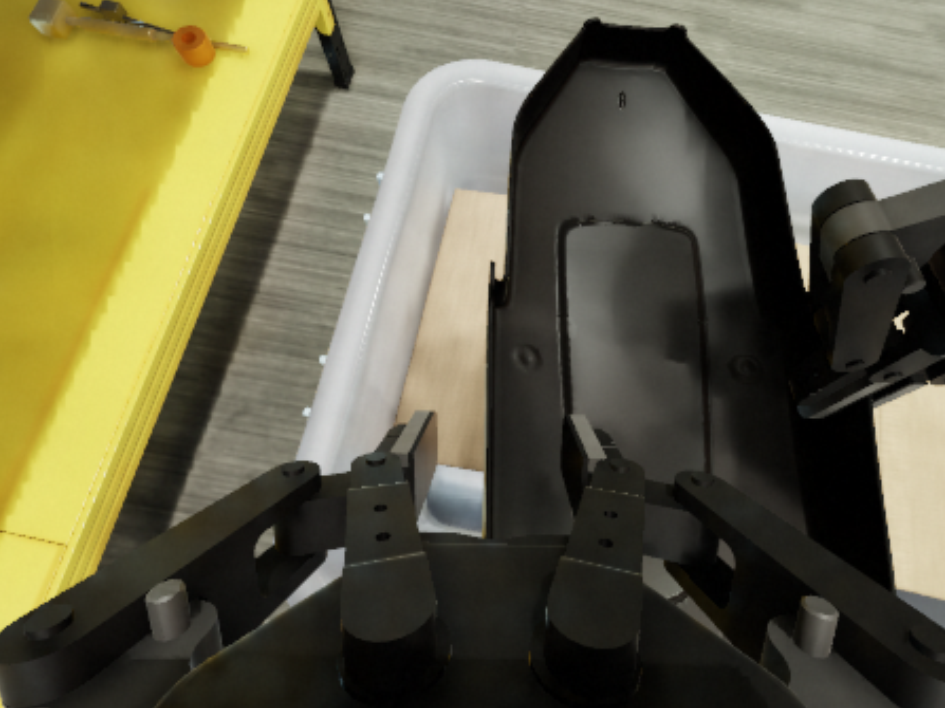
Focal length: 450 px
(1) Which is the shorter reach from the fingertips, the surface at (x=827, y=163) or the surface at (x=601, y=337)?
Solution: surface at (x=601, y=337)
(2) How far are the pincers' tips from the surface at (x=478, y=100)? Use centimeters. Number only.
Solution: 35.2
